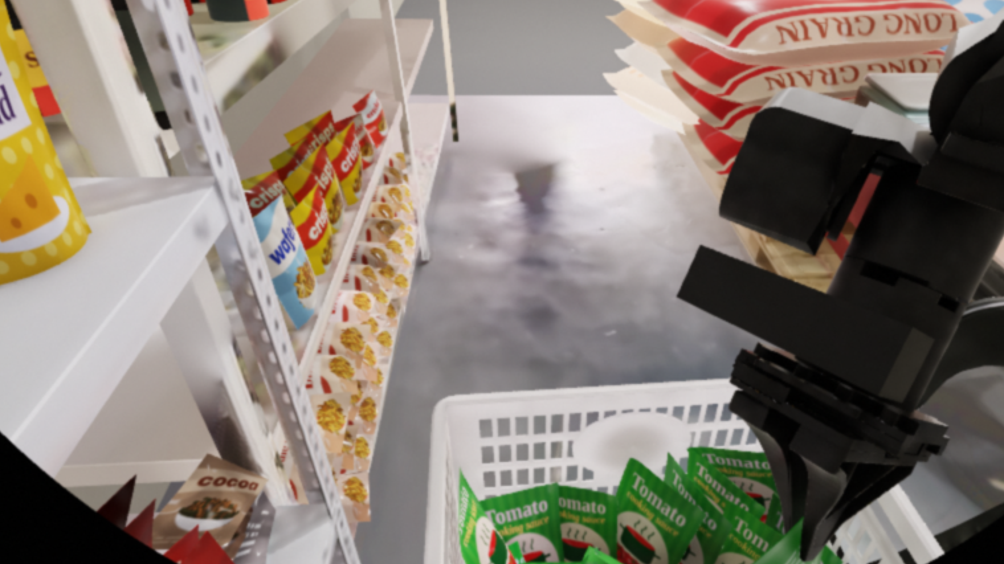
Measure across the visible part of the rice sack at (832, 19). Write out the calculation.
Physical span: about 92.8 cm
Edge pixels: (670, 28), (961, 13)
Span in the image = sqrt((961 - 670)^2 + (28 - 13)^2) = 291 px
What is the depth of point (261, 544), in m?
0.66
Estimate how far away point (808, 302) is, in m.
0.22
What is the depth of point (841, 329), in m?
0.21
